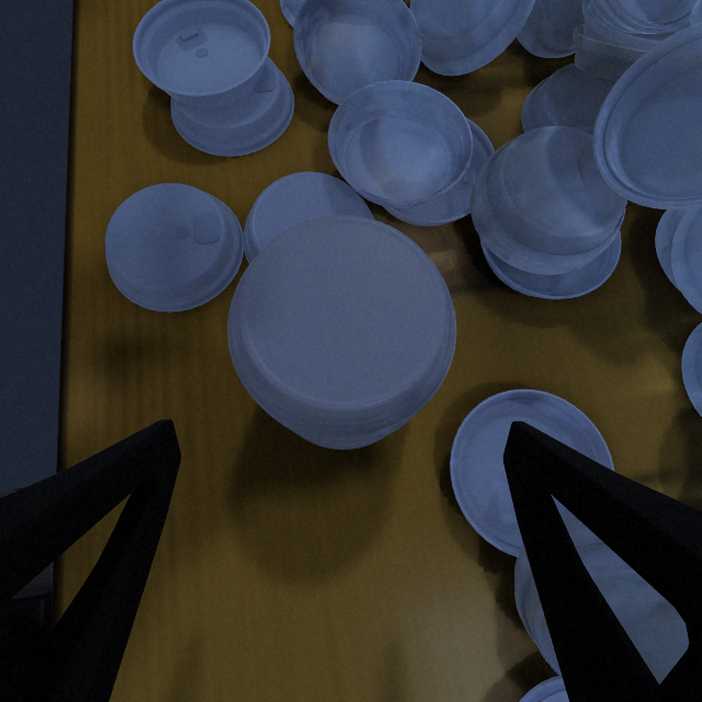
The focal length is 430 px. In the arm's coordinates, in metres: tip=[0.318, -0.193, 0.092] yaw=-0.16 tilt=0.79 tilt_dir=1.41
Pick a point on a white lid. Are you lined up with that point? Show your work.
White lid: pixel (269, 113)
Spot straight below the gripper: (343, 453)
Gap right in the image ~ -0.049 m
Gap up in the image ~ 0.213 m
Image right, in the arm's axes = (cos(yaw), sin(yaw)) = (cos(-0.16), sin(-0.16)) = (0.987, -0.159)
Image up, in the arm's axes = (-sin(yaw), cos(yaw)) = (0.159, 0.987)
Move = gap right * image right + gap up * image up = -0.049 * (0.987, -0.159) + 0.213 * (0.159, 0.987) = (-0.014, 0.218) m
Target = tip + move = (0.318, -0.193) + (-0.014, 0.218) = (0.304, 0.025) m
Length of the move = sqrt((-0.014)**2 + 0.218**2) = 0.218 m
Lined up (within 0.02 m)? 0.218 >= 0.02, so no
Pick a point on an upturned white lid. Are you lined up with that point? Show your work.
Upturned white lid: pixel (230, 37)
Spot straight below the gripper: (343, 453)
Gap right in the image ~ -0.077 m
Gap up in the image ~ 0.270 m
Image right, in the arm's axes = (cos(yaw), sin(yaw)) = (cos(-0.16), sin(-0.16)) = (0.987, -0.159)
Image up, in the arm's axes = (-sin(yaw), cos(yaw)) = (0.159, 0.987)
Move = gap right * image right + gap up * image up = -0.077 * (0.987, -0.159) + 0.270 * (0.159, 0.987) = (-0.033, 0.279) m
Target = tip + move = (0.318, -0.193) + (-0.033, 0.279) = (0.285, 0.086) m
Length of the move = sqrt((-0.033)**2 + 0.279**2) = 0.281 m
Lined up (within 0.02 m)? 0.281 >= 0.02, so no
